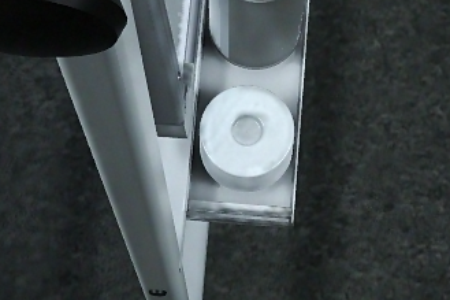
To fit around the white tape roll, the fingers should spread 0.062m.
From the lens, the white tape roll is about 1.017m away.
